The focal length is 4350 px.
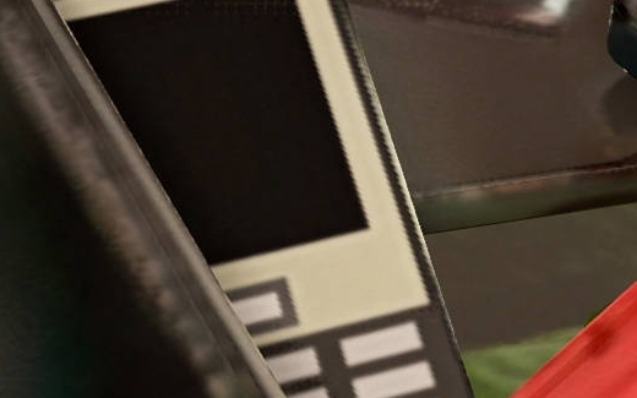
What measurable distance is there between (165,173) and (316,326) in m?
0.032

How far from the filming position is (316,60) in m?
0.545

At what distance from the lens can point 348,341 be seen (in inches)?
19.83

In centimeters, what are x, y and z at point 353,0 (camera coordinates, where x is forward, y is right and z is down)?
(58.4, 0.5, -2.7)

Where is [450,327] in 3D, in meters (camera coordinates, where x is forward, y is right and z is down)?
(0.508, 0.015, 0.015)

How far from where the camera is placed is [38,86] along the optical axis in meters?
0.526

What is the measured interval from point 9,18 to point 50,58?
0.043 feet

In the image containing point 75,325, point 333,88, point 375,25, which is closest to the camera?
point 75,325

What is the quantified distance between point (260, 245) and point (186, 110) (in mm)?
26

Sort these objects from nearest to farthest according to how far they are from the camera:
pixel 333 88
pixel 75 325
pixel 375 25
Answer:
pixel 75 325
pixel 333 88
pixel 375 25

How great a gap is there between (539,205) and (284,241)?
49 millimetres

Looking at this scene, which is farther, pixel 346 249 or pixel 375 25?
pixel 375 25

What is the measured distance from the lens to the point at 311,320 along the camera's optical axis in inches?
19.92

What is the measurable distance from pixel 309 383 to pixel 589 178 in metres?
0.071

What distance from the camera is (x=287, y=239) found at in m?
0.517

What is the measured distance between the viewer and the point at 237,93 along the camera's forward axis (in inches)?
21.17

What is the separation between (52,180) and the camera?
51.1 cm

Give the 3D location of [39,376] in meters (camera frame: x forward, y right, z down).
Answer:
(0.484, -0.031, 0.020)

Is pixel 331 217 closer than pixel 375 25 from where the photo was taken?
Yes

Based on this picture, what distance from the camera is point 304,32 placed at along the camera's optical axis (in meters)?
0.549

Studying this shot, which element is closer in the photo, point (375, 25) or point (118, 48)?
point (118, 48)

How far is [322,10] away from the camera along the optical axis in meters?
0.553
